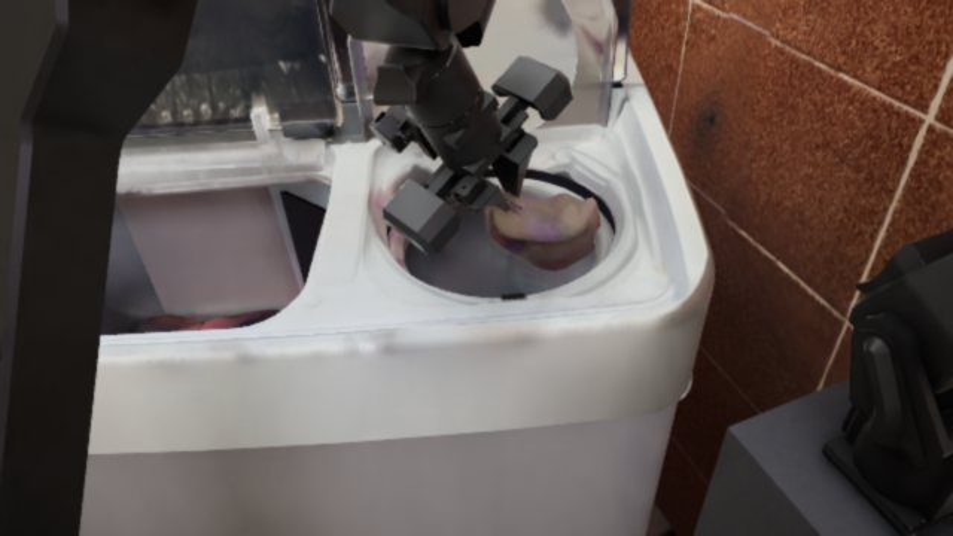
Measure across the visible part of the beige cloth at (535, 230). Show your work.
True size ≈ 10.5 cm
Edge pixels: (487, 227), (593, 234)
Apparent size = √((593 - 487)² + (234 - 227)²) = 106 px
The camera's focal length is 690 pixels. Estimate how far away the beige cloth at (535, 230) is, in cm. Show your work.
Depth = focal length · true size / apparent size = 690 · 10.5 / 106 = 68.3 cm
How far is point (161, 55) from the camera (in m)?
0.21
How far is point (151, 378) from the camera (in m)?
0.51
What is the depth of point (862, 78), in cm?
60.4
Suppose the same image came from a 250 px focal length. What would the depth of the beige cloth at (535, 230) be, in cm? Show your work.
Depth = focal length · true size / apparent size = 250 · 10.5 / 106 = 24.8 cm
